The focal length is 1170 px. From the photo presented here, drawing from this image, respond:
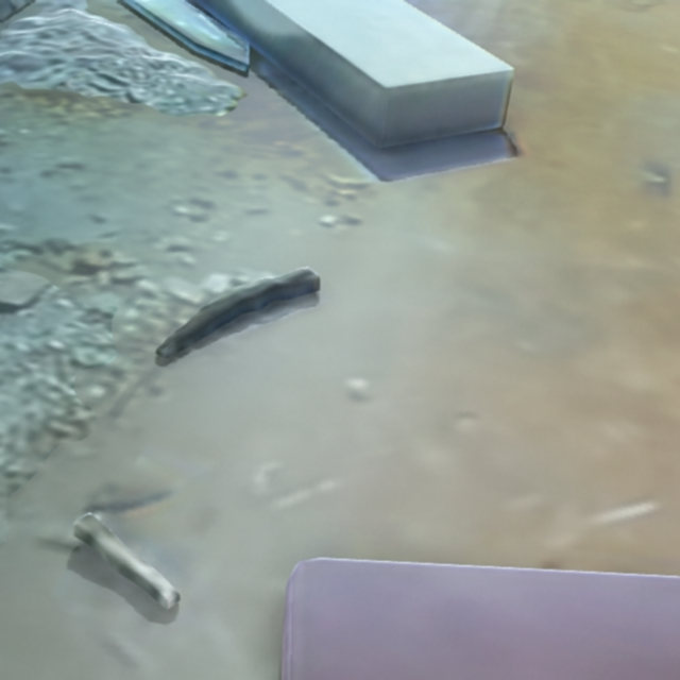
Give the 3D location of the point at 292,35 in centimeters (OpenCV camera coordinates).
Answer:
(-1.5, -9.7, 37.0)

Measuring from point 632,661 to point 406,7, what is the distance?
0.270 metres

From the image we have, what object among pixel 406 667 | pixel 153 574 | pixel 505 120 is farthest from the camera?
pixel 505 120

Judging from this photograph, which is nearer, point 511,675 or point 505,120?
point 511,675

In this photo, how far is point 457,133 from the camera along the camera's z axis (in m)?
0.353

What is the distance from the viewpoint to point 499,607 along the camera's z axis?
0.177m

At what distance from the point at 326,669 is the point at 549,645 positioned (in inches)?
1.32

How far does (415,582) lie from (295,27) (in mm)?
233

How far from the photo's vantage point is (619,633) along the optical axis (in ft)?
0.574

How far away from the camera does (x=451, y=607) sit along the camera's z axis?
17.6cm

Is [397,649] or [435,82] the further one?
[435,82]

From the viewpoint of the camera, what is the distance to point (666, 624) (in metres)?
0.177

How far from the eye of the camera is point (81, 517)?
196 mm

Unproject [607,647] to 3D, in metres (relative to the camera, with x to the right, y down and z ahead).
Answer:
(0.039, 0.045, 0.172)

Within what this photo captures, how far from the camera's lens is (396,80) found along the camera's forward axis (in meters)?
0.334

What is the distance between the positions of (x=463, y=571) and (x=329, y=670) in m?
0.030

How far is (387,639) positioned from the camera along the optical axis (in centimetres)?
17.0
